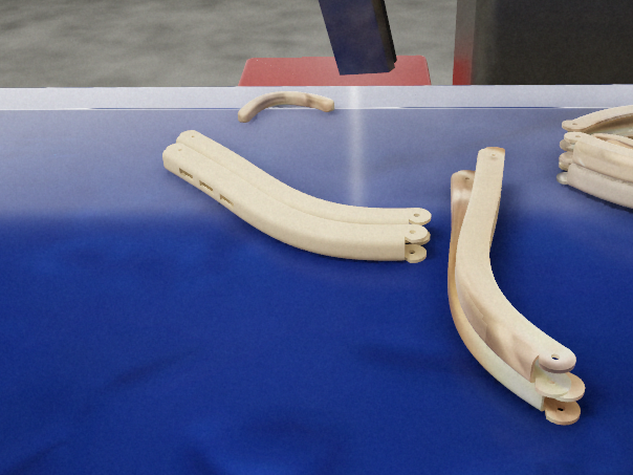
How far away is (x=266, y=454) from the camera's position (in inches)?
8.29

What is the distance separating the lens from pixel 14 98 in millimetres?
433

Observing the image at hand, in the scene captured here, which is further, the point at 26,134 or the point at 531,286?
the point at 26,134

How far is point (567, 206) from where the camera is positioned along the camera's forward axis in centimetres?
31.1

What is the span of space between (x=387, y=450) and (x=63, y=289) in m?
0.130

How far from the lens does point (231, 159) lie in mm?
332

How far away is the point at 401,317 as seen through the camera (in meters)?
0.257

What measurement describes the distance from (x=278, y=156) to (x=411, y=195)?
0.220ft

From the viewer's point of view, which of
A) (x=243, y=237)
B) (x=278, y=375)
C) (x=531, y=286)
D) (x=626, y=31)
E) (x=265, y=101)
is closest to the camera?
(x=278, y=375)

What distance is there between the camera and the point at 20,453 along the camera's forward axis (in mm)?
214

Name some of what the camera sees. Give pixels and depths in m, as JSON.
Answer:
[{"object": "beige curved bar", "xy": [209, 147], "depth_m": 0.343}, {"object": "beige hook", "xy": [270, 101], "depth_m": 0.400}]

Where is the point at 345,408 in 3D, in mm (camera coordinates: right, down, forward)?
(8, 48, 224)

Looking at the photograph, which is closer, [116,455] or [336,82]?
[116,455]

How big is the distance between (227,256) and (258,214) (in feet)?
0.065

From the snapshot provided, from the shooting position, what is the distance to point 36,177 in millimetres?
347

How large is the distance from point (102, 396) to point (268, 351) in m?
0.050

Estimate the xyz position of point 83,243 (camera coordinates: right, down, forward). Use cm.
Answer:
(-8.7, 0.2, 30.1)

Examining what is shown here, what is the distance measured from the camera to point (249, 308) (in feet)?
0.864
